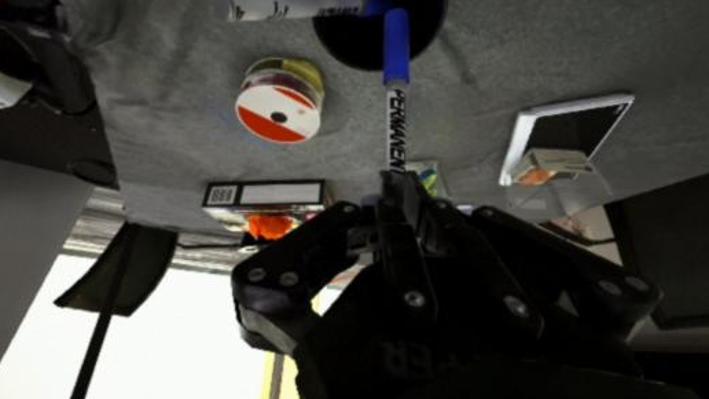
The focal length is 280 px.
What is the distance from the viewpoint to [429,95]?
358mm

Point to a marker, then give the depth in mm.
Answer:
(396, 88), 170 mm

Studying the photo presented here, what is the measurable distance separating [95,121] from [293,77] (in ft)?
5.890

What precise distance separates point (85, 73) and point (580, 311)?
5.809ft

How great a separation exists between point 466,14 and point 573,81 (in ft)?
0.569

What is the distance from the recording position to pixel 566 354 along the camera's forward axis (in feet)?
0.231

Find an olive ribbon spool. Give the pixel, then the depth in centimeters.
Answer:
(312,72), 31.6 centimeters

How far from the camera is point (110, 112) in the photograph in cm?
39.3

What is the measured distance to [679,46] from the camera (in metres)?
0.292

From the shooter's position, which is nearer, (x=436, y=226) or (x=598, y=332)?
(x=598, y=332)

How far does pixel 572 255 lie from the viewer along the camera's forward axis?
0.100 meters

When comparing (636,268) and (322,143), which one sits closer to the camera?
(322,143)

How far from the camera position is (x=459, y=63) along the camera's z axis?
31.2 cm

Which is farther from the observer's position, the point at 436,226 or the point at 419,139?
the point at 419,139

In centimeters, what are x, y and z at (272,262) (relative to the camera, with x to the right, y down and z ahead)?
(-2.6, 1.9, 8.9)

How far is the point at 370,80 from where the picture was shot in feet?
1.108

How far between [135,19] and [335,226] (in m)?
0.328

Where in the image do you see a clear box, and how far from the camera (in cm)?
(557,178), 38.8 cm

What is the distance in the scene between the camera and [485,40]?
28.9cm

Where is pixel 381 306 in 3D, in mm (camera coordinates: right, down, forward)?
(7, 28, 80)
